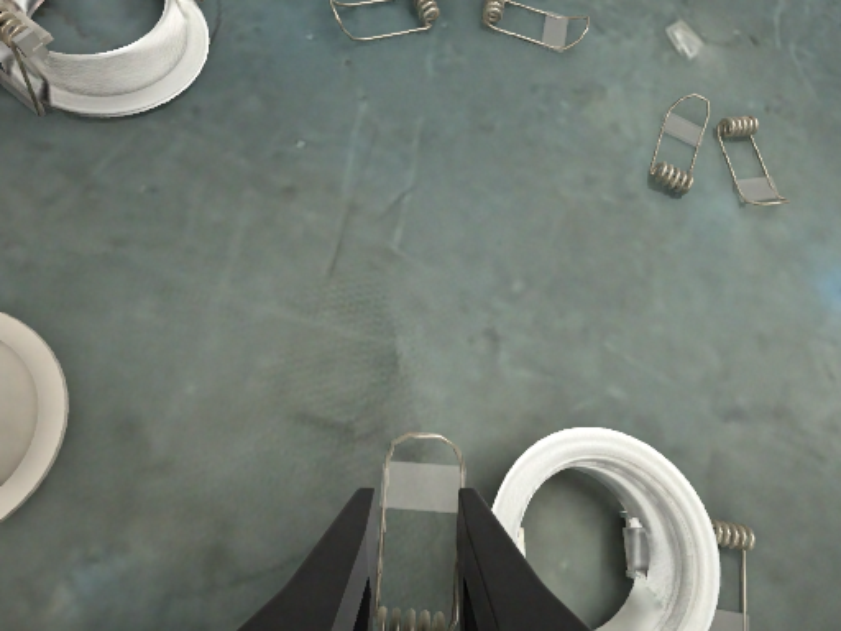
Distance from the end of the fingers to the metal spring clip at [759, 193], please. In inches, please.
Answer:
7.3 in.
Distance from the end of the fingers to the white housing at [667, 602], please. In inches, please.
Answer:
3.1 in.
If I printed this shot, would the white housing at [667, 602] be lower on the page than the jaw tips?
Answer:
Yes.
